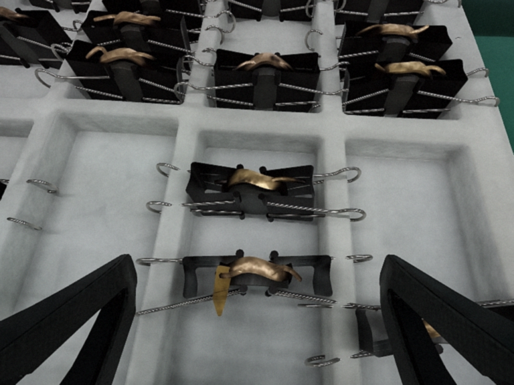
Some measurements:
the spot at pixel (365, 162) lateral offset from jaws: 8.4 centimeters to the right
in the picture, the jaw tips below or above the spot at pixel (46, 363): above
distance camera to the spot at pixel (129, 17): 20.9 centimeters
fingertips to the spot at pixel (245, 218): 9.1 centimeters
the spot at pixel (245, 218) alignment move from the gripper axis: 0.8 centimeters to the left / 3.7 centimeters down
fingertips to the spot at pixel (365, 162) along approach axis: 11.9 centimeters
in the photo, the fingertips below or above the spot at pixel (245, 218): below
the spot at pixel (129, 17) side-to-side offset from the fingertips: 9.7 centimeters to the left
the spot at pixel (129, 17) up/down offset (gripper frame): 8.7 centimeters up
